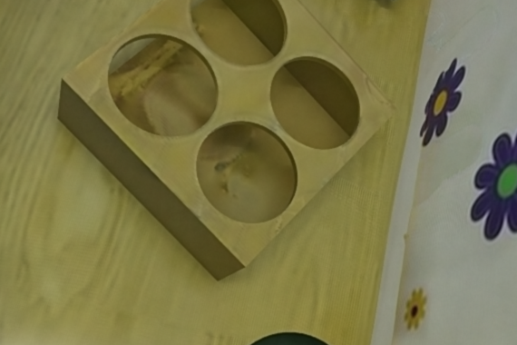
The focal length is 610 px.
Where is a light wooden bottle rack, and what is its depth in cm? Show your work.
Position in the image: (250, 151)
Edge pixels: (130, 193), (317, 20)
Apparent size = √((317 - 130)² + (193 - 20)²) = 255 px
Physical size ≈ 18.1 cm
Depth = focal length · physical size / apparent size = 610 · 18.1 / 255 = 43.3 cm
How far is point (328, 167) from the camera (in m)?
0.416
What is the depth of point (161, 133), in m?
0.435
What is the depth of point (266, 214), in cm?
45.3
